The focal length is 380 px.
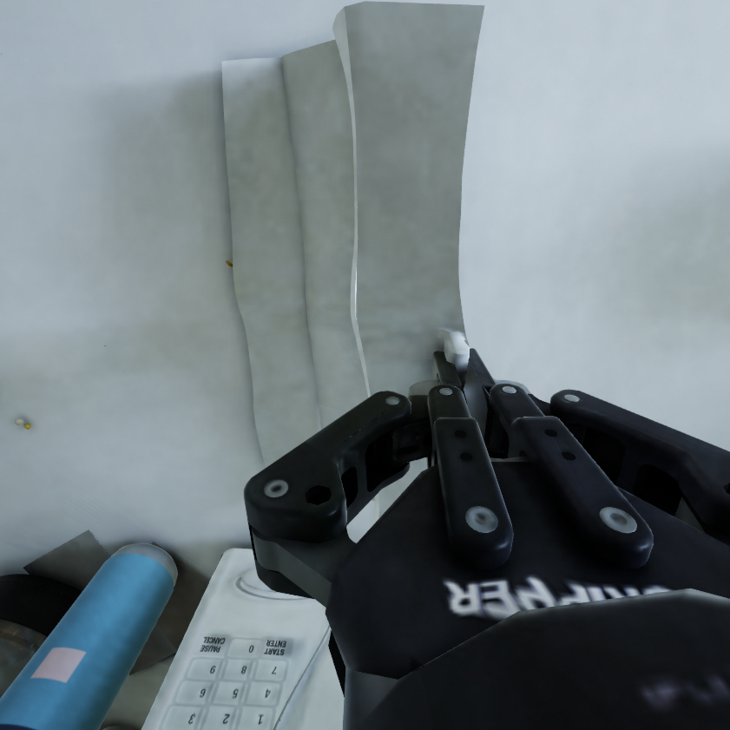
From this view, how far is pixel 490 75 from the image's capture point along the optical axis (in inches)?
7.73

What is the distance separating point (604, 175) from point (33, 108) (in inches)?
13.46

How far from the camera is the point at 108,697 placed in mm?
271

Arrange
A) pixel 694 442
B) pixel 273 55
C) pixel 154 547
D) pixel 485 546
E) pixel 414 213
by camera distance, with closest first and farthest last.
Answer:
pixel 485 546
pixel 694 442
pixel 414 213
pixel 273 55
pixel 154 547

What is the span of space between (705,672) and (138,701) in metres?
0.610

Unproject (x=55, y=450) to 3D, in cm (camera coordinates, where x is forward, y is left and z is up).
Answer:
(31.9, 25.1, -6.8)

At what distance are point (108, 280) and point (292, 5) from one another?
0.203 m

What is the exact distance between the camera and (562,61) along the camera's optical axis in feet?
0.628

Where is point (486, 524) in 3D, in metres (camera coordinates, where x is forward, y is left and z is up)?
(0.072, -0.023, -0.029)

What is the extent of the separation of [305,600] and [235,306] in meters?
0.218

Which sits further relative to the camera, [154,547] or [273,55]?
[154,547]

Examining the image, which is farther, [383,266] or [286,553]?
[383,266]

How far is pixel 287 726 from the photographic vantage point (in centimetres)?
22.5

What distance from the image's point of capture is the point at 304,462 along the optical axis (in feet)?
0.318

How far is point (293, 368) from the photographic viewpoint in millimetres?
266

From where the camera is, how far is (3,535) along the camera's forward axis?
1.185 feet

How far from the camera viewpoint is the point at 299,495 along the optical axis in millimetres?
87

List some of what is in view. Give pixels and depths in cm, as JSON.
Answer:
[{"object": "paper towel", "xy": [349, 205], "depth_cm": 20.6}]
